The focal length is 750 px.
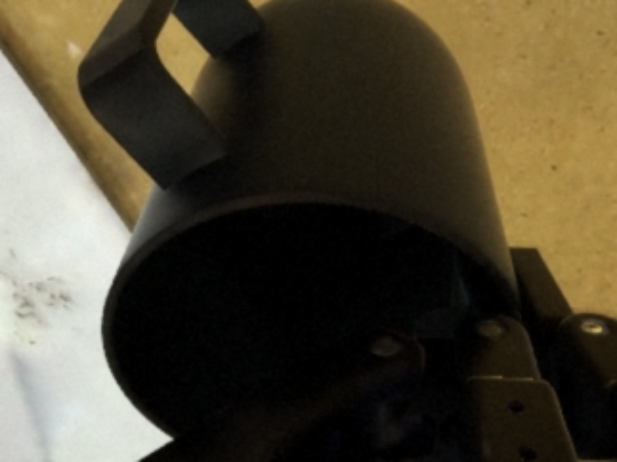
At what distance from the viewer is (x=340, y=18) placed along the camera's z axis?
0.573ft

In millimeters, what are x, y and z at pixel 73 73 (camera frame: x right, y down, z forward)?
(-104, -70, 338)

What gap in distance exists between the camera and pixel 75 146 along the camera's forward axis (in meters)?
0.356

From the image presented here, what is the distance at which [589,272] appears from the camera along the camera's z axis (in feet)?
1.307

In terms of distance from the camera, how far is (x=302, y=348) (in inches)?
7.83

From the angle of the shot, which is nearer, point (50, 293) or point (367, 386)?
point (367, 386)

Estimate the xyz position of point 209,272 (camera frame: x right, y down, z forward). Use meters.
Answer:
(-0.026, 0.010, 0.198)

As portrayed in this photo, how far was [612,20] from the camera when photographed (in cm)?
30.4

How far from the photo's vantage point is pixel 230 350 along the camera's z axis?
190 mm

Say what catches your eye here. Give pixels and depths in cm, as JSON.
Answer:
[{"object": "black cup", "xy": [342, 222], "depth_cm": 22.0}]

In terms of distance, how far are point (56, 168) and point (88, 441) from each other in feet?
0.746

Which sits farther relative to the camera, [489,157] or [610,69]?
[489,157]

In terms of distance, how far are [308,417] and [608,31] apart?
26.6cm

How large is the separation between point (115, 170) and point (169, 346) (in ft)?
0.705

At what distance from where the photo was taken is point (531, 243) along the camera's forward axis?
0.387 metres

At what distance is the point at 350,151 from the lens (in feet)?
0.431

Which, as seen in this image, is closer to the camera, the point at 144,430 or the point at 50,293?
the point at 50,293

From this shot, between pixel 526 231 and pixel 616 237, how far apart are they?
0.047m
